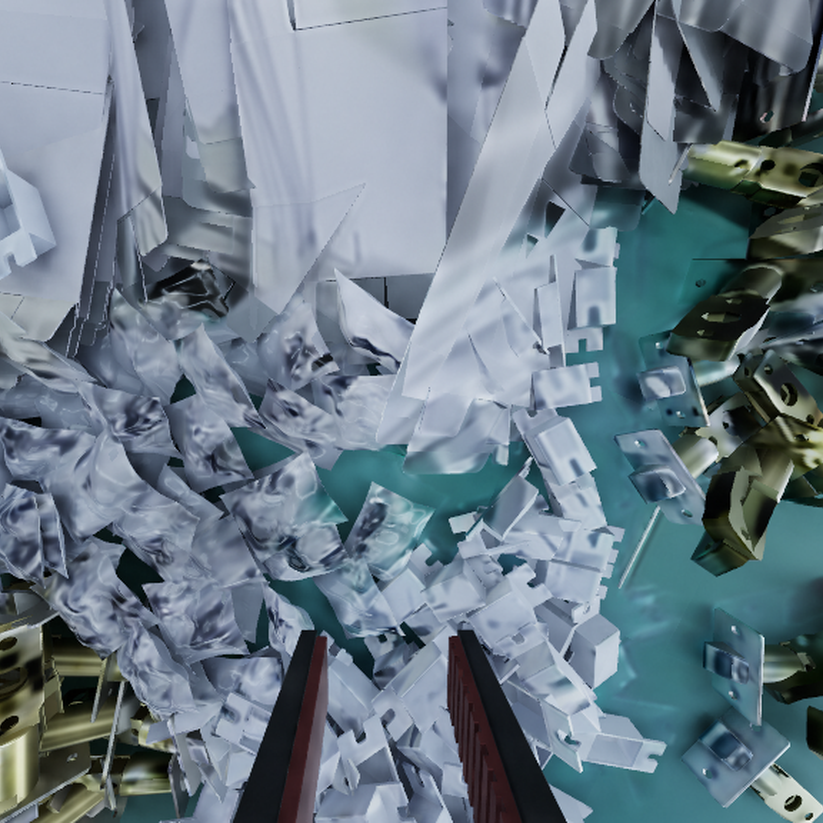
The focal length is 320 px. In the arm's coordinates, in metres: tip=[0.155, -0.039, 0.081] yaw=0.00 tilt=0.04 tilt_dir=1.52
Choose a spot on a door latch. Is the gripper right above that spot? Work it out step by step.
Door latch: at (742, 760)
Where the gripper would land: (378, 519)
Gap right in the picture ≈ 0.234 m
Gap up in the picture ≈ -0.156 m
Picture right, in the arm's axes = (cos(yaw), sin(yaw)) = (cos(0.00), sin(0.00)) = (1.000, 0.000)
Picture up, in the arm's axes = (-sin(yaw), cos(yaw)) = (0.000, 1.000)
Move = gap right · picture right + gap up · picture up = 0.234 · (1.000, 0.000) + (-0.156) · (0.000, 1.000) = (0.234, -0.156) m
Goal = tip + move = (0.155, -0.039) + (0.234, -0.156) = (0.389, -0.195) m
Length of the move = √(0.234² + (-0.156)²) = 0.281 m
Lined up (within 0.02 m)? 0.281 ≥ 0.02, so no
